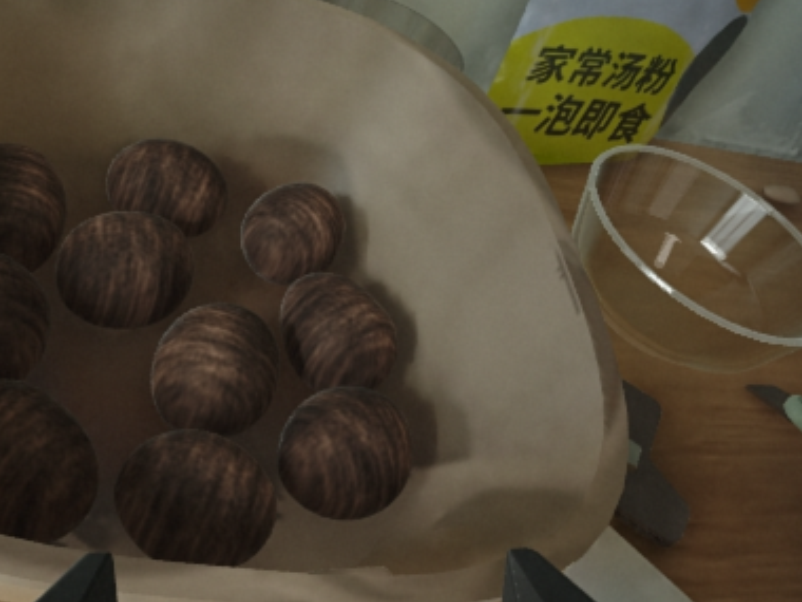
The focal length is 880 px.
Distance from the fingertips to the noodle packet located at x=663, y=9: 43.8 cm.
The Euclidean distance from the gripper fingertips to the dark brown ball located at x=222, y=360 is 17.6 cm.
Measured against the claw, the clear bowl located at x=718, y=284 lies right.
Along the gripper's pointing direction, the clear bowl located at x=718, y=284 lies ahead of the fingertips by 32.1 cm.
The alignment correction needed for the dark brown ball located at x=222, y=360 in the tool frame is 2.4 cm to the left and 6.4 cm down.
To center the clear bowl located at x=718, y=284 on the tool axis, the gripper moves 21.5 cm to the right and 11.4 cm down.
